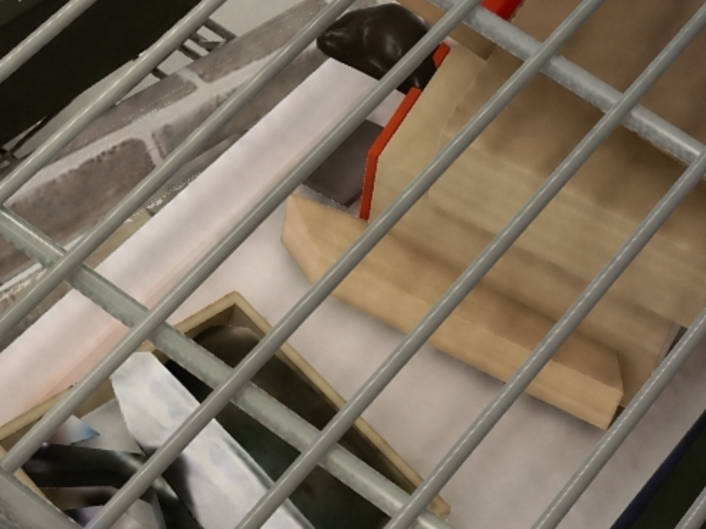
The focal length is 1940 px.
Operator: Camera distance of pixel 665,381?
Robot: 36.0 cm from the camera.
Operator: Distance of pixel 665,381 relative to pixel 131,247?
Robot: My estimate is 51.7 cm.
Operator: Is the camera more than 70 cm away from pixel 242,71? Yes or no?
Robot: yes
Operator: Out of pixel 131,247 and pixel 117,164, which is closer in?
Robot: That would be pixel 131,247.
